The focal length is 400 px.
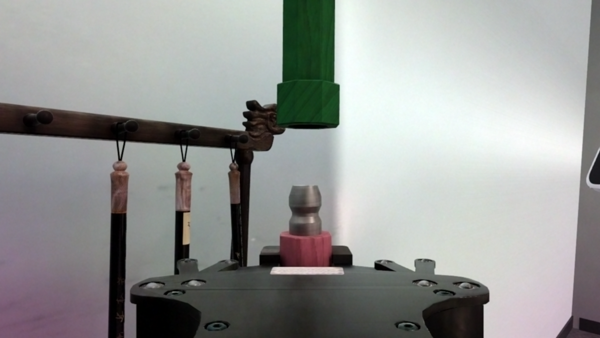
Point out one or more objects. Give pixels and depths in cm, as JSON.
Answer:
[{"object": "black hanging brush", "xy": [183, 241], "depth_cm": 24.5}, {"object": "thick green cylinder", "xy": [312, 75], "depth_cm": 14.8}]

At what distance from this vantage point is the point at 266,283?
104 millimetres

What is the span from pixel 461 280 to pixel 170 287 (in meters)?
0.076

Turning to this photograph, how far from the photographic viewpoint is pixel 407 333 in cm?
7.2

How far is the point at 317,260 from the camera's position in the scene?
0.149 m

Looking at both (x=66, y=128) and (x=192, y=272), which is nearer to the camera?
(x=192, y=272)

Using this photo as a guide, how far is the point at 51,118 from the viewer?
0.593 ft

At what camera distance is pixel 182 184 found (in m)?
0.244

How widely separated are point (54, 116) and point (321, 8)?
143 mm

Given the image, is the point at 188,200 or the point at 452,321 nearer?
the point at 452,321

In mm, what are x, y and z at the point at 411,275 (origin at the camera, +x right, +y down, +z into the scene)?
(31, 30, 111)

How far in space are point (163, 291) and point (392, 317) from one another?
5.4 cm

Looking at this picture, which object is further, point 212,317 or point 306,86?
point 306,86

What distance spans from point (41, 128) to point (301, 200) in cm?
13.6

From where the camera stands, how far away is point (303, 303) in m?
0.089

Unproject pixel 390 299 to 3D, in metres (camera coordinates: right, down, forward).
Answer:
(0.020, 0.030, 0.091)

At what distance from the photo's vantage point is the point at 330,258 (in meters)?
0.154

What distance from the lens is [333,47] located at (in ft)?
0.502
